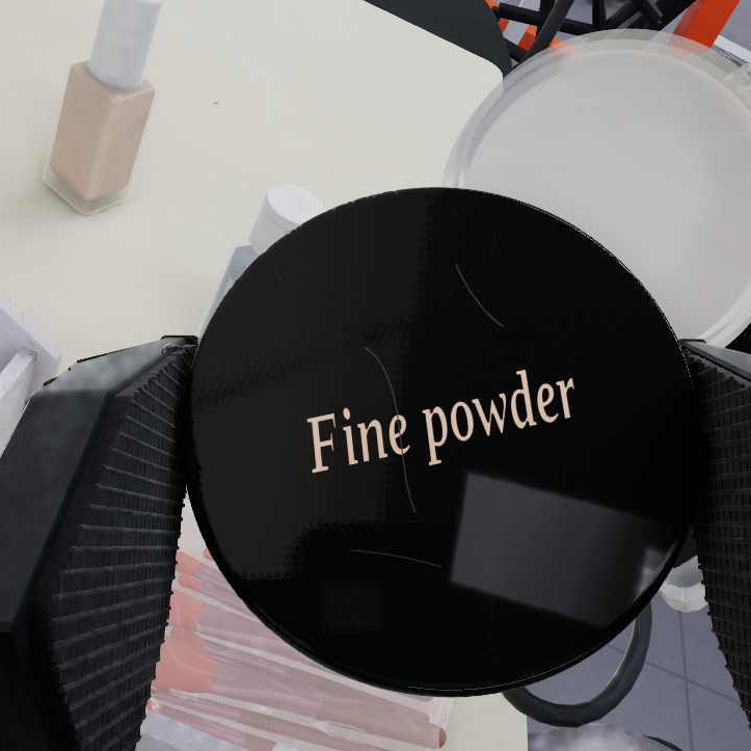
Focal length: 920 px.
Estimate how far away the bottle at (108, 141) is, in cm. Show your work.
Actual size: about 4.0 cm
Opposite edges: (53, 125), (141, 151)
Size in pixels = sqrt((141 - 53)^2 + (151 - 125)^2) = 92 px
Depth = focal length * actual size / size in pixels = 920 * 4.0 / 92 = 40.0 cm
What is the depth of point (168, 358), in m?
0.093
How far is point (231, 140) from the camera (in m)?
0.535
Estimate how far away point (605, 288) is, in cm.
9.5
